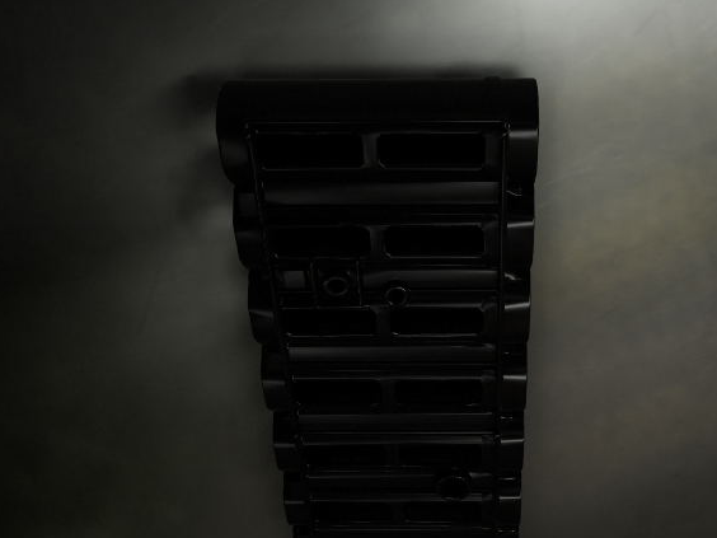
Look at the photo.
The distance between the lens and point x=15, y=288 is 22.7 centimetres.
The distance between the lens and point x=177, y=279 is 22.0 centimetres.
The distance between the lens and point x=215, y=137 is 19.8 centimetres.
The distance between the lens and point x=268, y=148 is 19.2 centimetres.
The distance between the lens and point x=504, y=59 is 17.9 centimetres.
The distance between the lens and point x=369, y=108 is 16.9 centimetres.
